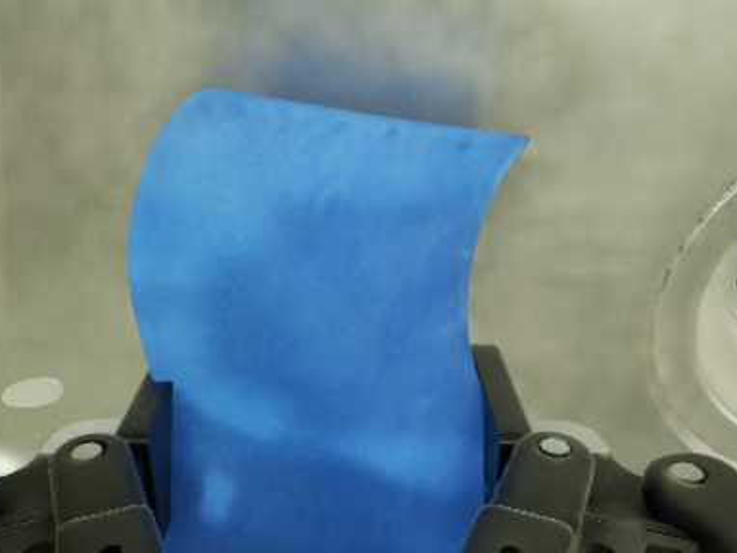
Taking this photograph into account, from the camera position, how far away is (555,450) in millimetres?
117

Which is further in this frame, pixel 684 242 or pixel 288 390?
pixel 684 242

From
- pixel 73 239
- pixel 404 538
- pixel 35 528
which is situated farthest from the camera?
pixel 73 239

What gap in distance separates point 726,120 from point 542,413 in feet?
0.311

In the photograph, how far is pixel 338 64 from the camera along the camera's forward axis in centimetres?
18.2

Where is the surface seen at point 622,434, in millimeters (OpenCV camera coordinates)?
(76, 47, 228)

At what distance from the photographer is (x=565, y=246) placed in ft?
0.666

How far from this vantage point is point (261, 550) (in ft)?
0.453

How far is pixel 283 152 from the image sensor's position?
5.77 inches

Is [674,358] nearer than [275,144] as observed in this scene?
No

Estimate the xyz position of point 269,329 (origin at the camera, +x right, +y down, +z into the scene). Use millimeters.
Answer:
(-19, 10, 143)

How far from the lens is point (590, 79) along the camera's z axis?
0.183 meters

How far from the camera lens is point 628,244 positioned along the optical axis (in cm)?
20.2

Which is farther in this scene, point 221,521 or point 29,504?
point 221,521

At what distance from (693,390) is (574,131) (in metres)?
0.089

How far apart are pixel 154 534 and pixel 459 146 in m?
0.090

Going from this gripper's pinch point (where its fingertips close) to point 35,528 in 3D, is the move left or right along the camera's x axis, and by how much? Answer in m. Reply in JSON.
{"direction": "left", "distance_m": 0.041}

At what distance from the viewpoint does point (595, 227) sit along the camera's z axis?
200mm

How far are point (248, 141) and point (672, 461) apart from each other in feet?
0.305

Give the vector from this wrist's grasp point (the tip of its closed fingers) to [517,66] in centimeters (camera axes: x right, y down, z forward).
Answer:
(4.4, -7.1, 1.4)

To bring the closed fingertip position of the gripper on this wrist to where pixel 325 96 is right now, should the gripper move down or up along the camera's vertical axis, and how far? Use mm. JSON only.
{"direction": "up", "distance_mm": 65}

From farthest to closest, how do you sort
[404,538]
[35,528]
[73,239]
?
[73,239], [404,538], [35,528]

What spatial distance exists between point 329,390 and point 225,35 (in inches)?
3.58

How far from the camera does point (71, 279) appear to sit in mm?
210

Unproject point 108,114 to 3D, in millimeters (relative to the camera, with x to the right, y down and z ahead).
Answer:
(-65, -40, 189)

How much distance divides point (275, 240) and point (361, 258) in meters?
0.017

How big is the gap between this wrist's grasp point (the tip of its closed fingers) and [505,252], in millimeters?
64
